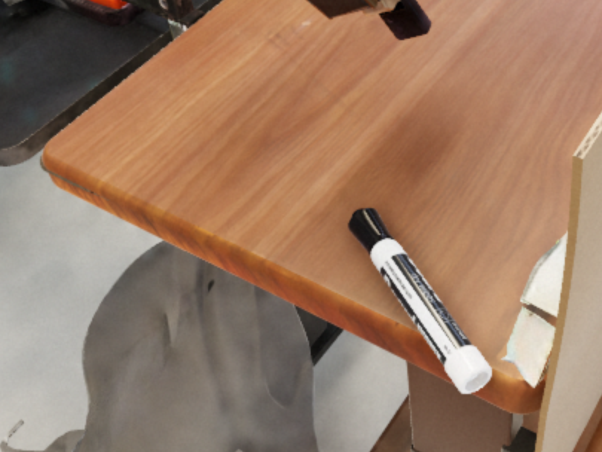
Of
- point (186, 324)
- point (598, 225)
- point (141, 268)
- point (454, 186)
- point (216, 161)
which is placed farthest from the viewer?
point (141, 268)

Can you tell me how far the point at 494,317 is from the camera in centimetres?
41.9

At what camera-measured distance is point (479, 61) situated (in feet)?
1.81

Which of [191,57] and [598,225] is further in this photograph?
[191,57]

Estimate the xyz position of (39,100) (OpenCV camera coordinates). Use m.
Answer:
(-0.183, -0.089, 0.619)

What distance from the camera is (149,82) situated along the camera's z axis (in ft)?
1.91

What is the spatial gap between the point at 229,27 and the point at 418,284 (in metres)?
0.28

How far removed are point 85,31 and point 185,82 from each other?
13.7cm

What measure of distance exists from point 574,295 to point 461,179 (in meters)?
0.18

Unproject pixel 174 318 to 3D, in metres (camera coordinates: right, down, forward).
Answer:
(-0.140, 0.104, 0.976)

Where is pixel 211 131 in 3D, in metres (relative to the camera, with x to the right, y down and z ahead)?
(-0.056, -0.060, 0.541)

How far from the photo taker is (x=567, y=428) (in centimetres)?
45.0

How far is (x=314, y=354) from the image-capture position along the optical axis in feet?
4.07

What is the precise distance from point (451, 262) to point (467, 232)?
0.02 metres

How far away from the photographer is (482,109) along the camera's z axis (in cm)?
52.2

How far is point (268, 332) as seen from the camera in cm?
100.4

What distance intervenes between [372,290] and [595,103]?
196 mm

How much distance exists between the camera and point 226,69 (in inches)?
22.92

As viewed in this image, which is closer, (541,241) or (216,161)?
(541,241)

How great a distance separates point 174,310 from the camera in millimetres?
976

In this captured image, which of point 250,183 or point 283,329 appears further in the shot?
point 283,329

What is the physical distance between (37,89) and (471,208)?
336 mm

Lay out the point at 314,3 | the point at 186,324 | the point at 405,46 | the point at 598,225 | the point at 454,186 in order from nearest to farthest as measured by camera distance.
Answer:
the point at 598,225
the point at 314,3
the point at 454,186
the point at 405,46
the point at 186,324
